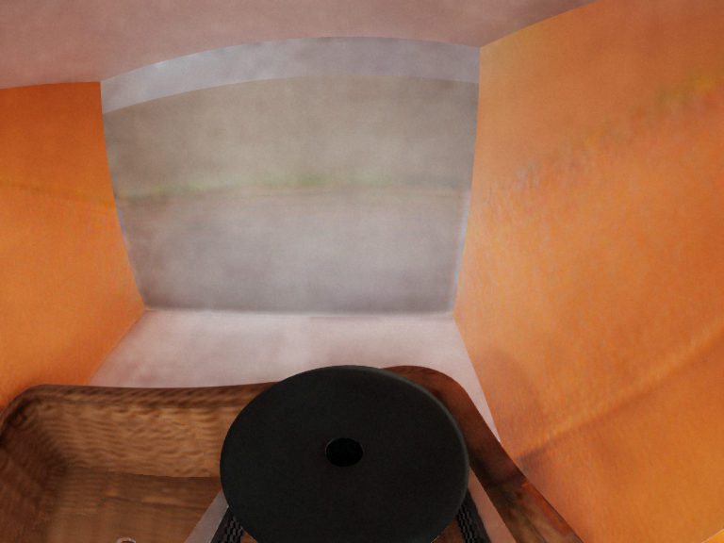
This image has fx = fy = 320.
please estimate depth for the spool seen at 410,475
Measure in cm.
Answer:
Around 9.6 cm.
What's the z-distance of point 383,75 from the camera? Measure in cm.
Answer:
Approximately 24.7 cm.
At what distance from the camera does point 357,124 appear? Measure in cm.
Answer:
Maybe 26.8 cm.
